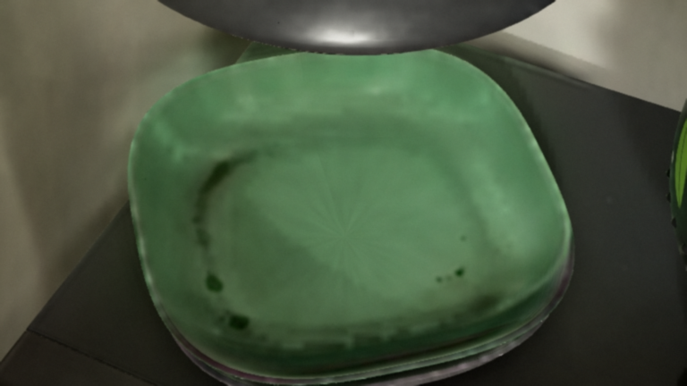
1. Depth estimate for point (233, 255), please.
0.407 m
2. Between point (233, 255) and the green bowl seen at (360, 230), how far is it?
0.043 m
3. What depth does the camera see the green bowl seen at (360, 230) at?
0.415 m
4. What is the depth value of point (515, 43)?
0.545 m
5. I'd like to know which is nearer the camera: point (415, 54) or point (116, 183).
point (415, 54)
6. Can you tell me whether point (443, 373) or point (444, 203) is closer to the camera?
point (443, 373)
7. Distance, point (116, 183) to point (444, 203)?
0.205 m
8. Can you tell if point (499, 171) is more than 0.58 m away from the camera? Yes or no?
no
